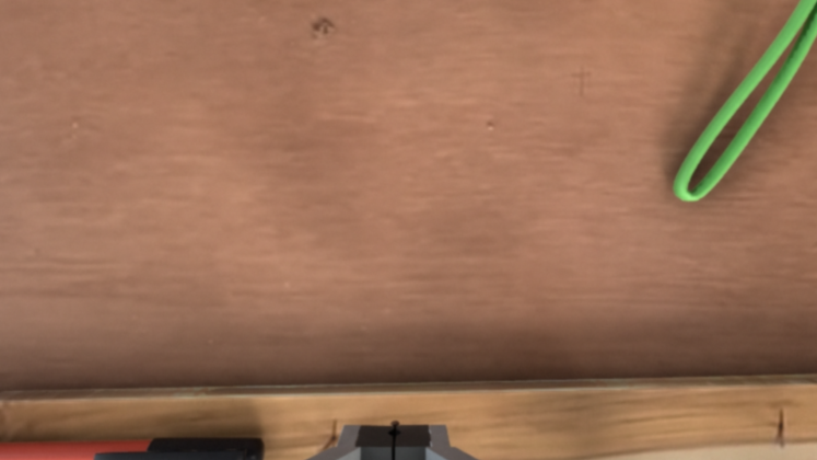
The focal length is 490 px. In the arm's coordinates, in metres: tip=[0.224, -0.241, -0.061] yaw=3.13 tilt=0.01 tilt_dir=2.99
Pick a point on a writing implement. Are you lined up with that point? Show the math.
Writing implement: pixel (191, 453)
Where the gripper would land: (396, 421)
Gap right in the image ≈ -0.064 m
Gap up in the image ≈ -0.005 m
Image right, in the arm's axes = (cos(yaw), sin(yaw)) = (cos(3.13), sin(3.13)) = (-1.000, 0.012)
Image up, in the arm's axes = (-sin(yaw), cos(yaw)) = (-0.012, -1.000)
Move = gap right × image right + gap up × image up = -0.064 × (-1.000, 0.012) + (-0.005) × (-0.012, -1.000) = (0.064, 0.004) m
Goal = tip + move = (0.224, -0.241) + (0.064, 0.004) = (0.288, -0.237) m
Length of the move = √(0.064² + 0.004²) = 0.064 m
Lined up (within 0.02 m)? 0.064 ≥ 0.02, so no
